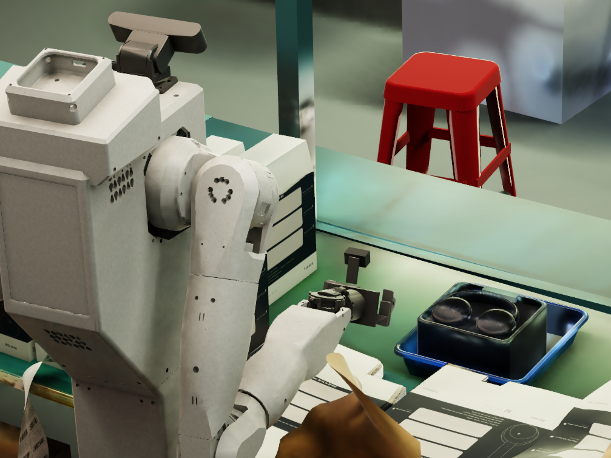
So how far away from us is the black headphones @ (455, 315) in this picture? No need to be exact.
418cm
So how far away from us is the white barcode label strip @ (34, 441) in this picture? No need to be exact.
426cm
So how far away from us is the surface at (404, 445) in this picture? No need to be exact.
350cm
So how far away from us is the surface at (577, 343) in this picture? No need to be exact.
434cm
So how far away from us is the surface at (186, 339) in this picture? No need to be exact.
346cm
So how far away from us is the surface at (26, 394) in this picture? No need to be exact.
420cm
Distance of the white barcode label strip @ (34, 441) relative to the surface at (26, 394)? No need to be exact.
11cm
